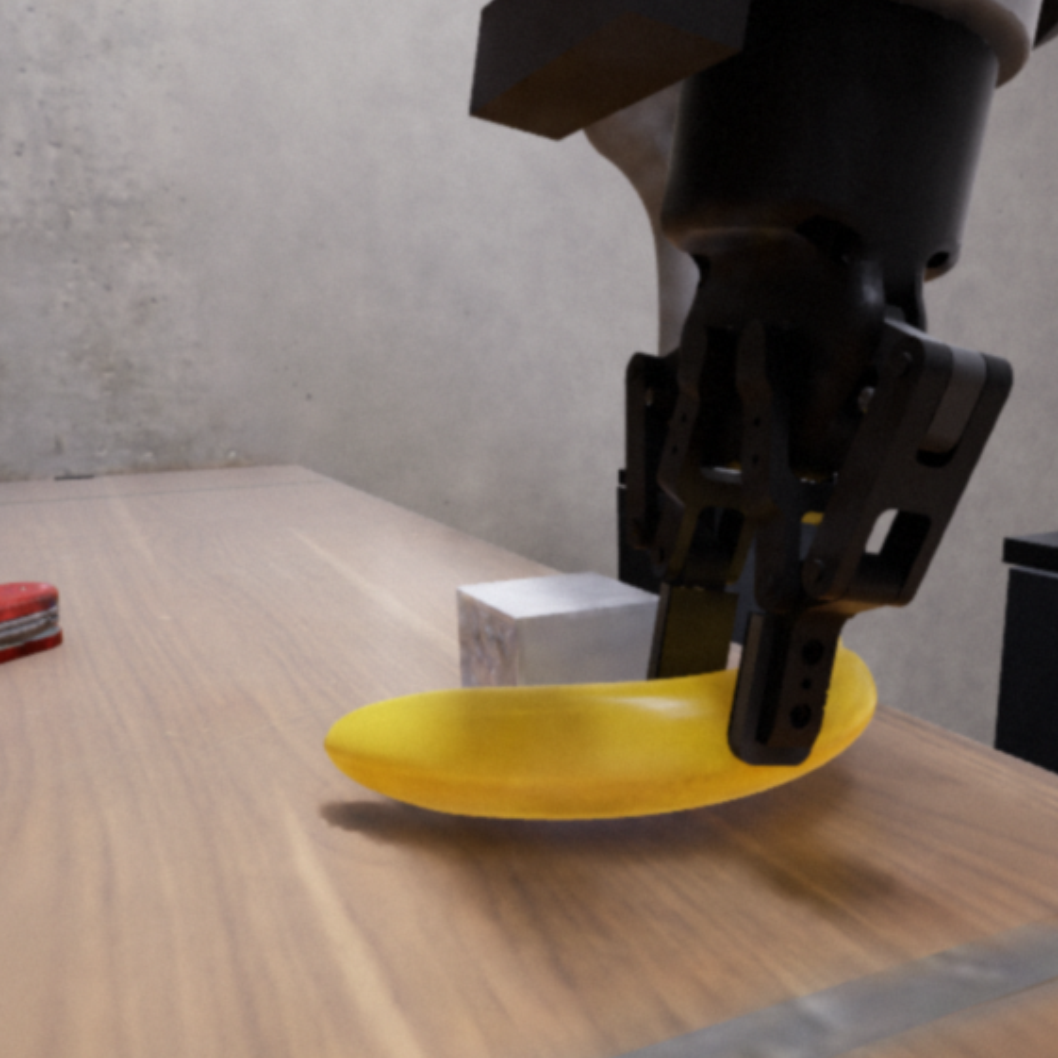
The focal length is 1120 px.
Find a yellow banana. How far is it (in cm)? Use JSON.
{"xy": [438, 745], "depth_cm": 29.1}
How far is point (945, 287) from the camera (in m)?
1.73
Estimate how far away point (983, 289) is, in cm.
175.7
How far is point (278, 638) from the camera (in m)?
0.53
